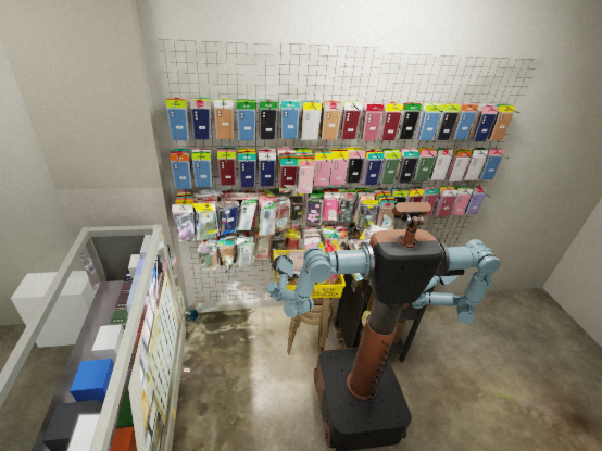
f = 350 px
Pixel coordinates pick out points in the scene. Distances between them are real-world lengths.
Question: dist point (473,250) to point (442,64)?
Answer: approx. 3.7 feet

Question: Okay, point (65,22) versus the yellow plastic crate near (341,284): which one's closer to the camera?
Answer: point (65,22)

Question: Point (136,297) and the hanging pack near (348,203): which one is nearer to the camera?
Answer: point (136,297)

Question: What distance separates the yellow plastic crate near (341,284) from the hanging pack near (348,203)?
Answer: approx. 1.8 feet

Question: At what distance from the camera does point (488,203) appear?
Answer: approx. 8.9 feet

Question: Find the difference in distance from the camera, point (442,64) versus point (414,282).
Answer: approx. 1.6 feet

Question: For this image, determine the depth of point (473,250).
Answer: approx. 5.3 feet

